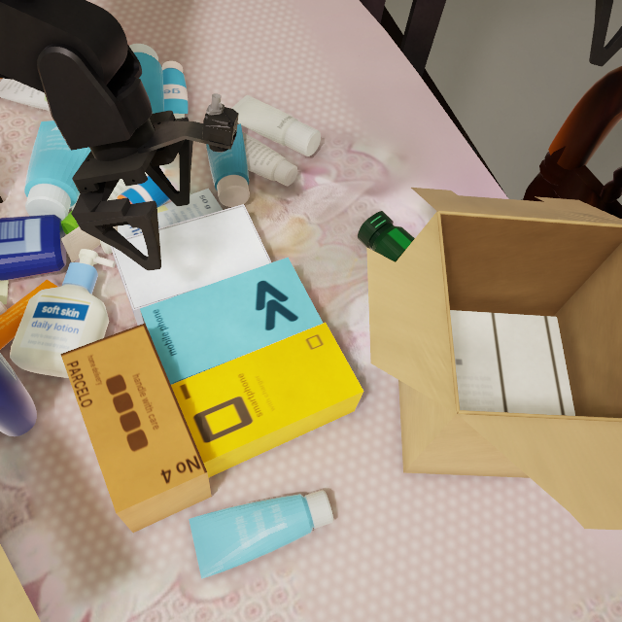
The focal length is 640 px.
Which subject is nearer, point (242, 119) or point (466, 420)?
point (466, 420)

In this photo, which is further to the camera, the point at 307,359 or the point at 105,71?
the point at 307,359

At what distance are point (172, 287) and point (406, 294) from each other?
0.291 metres

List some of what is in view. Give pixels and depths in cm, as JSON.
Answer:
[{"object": "small brown cardboard box", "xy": [145, 405], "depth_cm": 57.3}, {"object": "light blue tube", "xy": [261, 534], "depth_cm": 60.0}, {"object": "yellow phone box", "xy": [310, 380], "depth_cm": 64.0}, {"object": "light blue phone box", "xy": [225, 305], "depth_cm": 67.1}, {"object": "cream pump bottle", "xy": [51, 325], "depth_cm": 65.5}]

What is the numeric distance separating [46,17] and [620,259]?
1.804ft

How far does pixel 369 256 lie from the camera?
0.502 m

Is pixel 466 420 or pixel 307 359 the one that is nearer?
pixel 466 420

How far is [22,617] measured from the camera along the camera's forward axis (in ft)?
1.378

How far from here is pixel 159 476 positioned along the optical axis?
545 millimetres

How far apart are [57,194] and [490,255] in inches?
19.06

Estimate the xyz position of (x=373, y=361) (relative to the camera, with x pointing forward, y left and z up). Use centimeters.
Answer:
(46.0, -4.5, -3.6)

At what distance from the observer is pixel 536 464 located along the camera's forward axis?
46.4cm

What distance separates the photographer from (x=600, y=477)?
1.503ft

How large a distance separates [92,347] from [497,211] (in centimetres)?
40.5

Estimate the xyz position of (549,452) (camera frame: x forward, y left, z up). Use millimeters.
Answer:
(475, -177, -105)

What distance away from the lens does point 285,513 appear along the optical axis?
1.984 ft

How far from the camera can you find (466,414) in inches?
19.82

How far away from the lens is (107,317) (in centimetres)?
68.9
